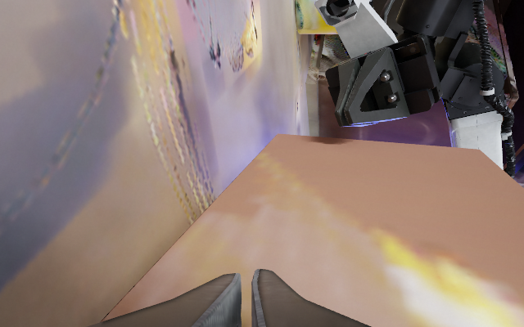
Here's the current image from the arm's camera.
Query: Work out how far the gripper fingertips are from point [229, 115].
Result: 0.258 m
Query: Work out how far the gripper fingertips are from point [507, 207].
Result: 0.169 m
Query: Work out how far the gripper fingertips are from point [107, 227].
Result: 0.115 m
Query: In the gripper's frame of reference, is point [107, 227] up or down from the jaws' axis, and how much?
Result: 0.014 m down
